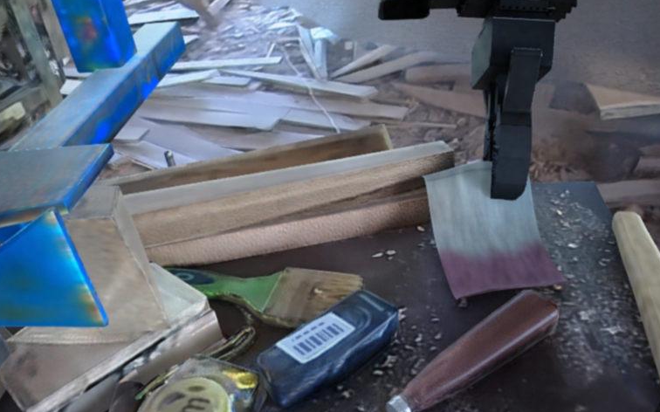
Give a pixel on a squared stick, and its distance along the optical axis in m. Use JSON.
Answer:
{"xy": [378, 220], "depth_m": 0.549}

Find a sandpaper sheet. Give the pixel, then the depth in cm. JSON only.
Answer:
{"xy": [484, 250], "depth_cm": 50.7}

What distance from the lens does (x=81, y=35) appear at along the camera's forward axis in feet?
0.969

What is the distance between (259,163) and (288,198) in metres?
0.113

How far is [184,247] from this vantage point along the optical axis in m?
0.530

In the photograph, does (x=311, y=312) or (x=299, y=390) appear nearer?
(x=299, y=390)

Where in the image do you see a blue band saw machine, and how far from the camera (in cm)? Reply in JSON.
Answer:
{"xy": [25, 259], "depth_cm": 19.0}

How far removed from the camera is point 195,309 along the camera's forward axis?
0.436 meters

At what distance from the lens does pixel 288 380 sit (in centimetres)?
39.2

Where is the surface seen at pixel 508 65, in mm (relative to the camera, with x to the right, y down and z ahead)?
(152, -119, 501)

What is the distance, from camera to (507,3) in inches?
20.16

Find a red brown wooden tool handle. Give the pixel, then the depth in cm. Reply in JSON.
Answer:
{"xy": [462, 369], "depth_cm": 39.1}

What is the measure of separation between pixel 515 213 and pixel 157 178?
1.177ft

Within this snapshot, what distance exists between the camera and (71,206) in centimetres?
19.2

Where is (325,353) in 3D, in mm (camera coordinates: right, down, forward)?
(-3, 102, 406)

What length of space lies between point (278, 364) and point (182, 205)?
178 millimetres

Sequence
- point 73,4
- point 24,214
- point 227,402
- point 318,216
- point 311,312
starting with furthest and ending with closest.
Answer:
point 318,216 > point 311,312 > point 227,402 > point 73,4 > point 24,214

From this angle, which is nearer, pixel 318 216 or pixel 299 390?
pixel 299 390

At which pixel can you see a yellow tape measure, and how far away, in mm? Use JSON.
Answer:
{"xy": [220, 378], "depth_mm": 402}

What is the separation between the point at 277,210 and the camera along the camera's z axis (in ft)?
1.744

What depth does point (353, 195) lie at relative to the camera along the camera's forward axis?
54.1 centimetres

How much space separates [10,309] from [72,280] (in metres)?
0.031
